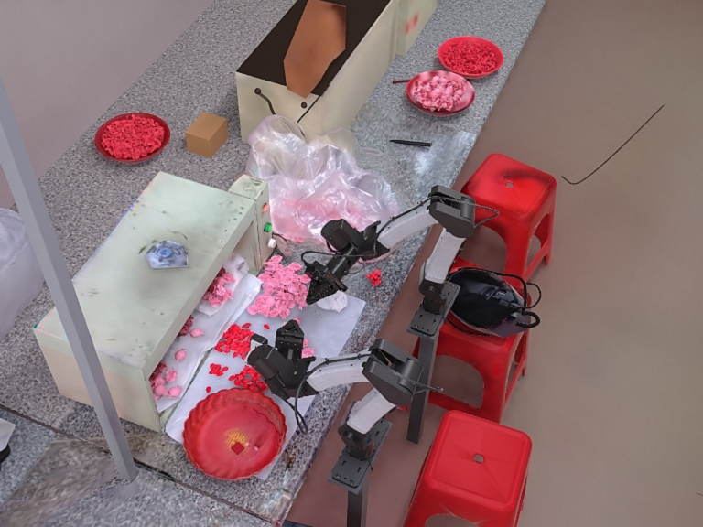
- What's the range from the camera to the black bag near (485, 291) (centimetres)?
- 266 cm
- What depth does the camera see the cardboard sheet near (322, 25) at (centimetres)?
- 281 cm
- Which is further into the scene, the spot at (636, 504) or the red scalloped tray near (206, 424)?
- the spot at (636, 504)
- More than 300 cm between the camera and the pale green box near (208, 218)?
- no
